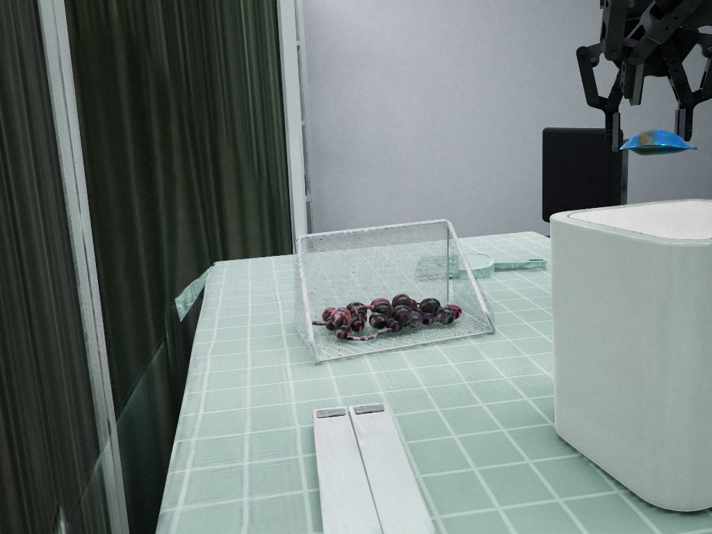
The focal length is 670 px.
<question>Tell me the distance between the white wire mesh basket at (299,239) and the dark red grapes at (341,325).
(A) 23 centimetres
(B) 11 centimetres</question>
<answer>B</answer>
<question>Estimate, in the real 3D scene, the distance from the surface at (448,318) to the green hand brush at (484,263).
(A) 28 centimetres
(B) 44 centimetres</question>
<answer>A</answer>
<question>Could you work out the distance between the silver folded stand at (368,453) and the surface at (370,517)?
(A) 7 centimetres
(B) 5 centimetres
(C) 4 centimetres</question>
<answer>A</answer>
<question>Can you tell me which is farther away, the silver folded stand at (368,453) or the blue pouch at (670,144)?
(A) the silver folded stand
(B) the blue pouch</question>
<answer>B</answer>
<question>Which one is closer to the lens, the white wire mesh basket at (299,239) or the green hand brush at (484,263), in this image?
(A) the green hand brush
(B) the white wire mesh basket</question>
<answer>B</answer>
